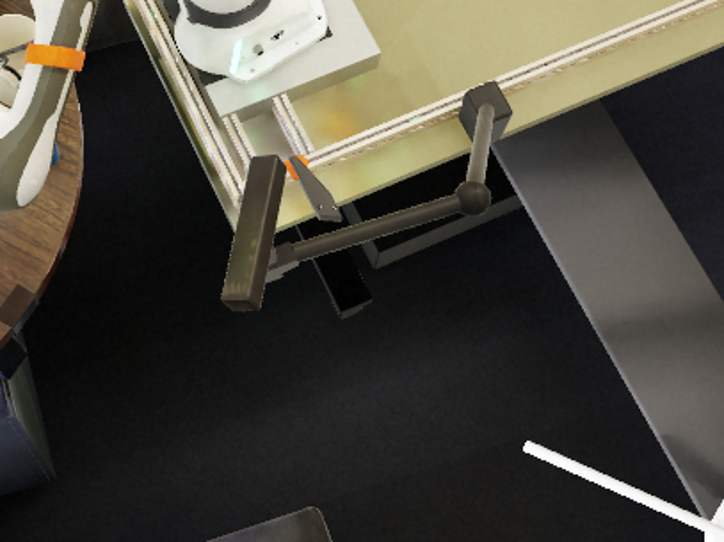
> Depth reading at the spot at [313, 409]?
I'd estimate 2.59 meters.
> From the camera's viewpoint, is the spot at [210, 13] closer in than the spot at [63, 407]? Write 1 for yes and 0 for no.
1
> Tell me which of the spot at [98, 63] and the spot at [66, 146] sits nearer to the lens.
Pretty sure it's the spot at [66, 146].
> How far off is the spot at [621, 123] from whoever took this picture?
Close to 2.87 meters.
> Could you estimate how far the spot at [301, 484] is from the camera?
The camera is 2.54 meters from the spot at [301, 484].
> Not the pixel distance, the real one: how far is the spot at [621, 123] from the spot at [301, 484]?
~1.04 meters
